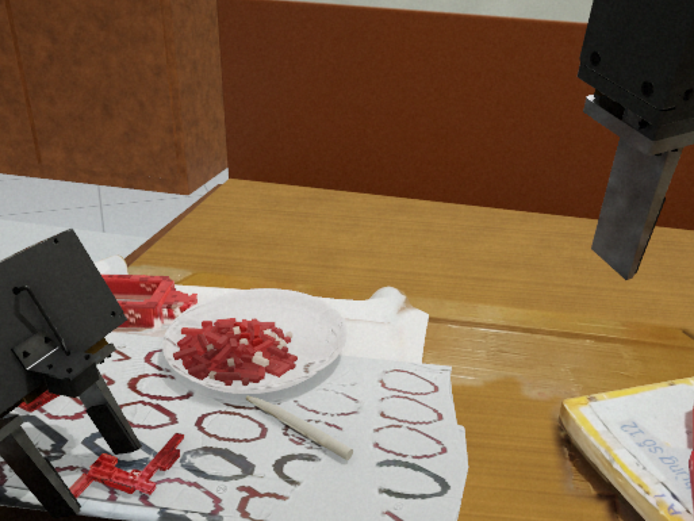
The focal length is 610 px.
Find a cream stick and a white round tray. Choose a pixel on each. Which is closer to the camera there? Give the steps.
Cream stick: at (307, 432), depth ≈ 50.4 cm
White round tray: at (314, 351), depth ≈ 61.7 cm
Compare the depths: 50.4 < 61.7
Answer: cream stick
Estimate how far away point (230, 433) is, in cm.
50.9
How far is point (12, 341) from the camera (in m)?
0.401
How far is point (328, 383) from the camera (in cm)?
57.5
